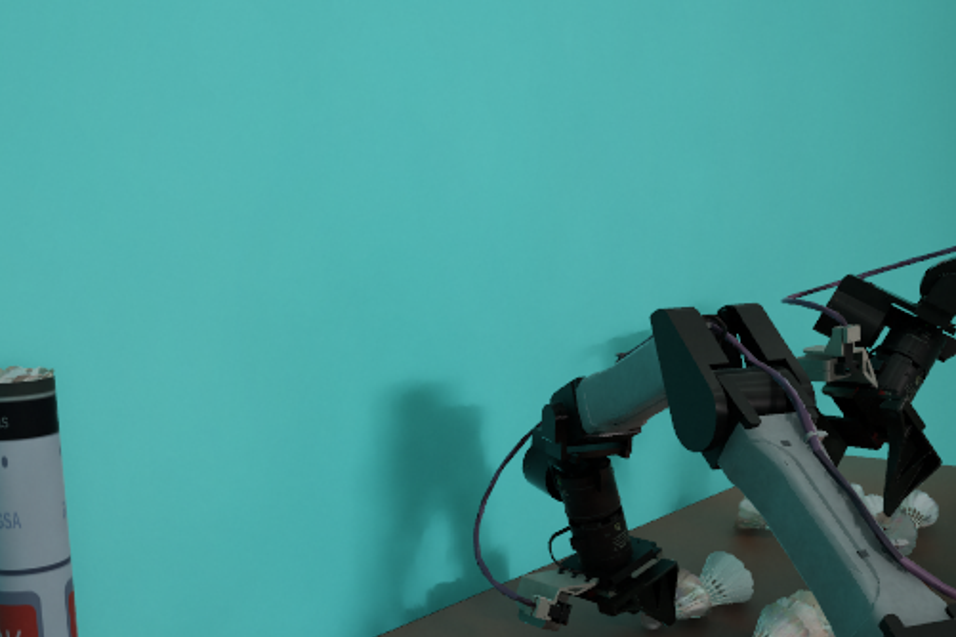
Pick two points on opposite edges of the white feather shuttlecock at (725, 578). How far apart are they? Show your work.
Real size ≈ 6.1 cm
Edges: (713, 553), (737, 602)
Apparent size = √((737 − 713)² + (602 − 553)²) = 55 px
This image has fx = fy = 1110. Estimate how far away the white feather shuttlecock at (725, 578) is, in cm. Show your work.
Distance = focal length × real size ÷ apparent size = 1110 × 6.1 ÷ 55 = 123.1 cm
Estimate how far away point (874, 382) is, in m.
1.134
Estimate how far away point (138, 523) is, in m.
0.960
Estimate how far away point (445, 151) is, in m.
1.219
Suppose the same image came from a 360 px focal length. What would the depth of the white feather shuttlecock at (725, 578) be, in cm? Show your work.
Distance = focal length × real size ÷ apparent size = 360 × 6.1 ÷ 55 = 39.9 cm
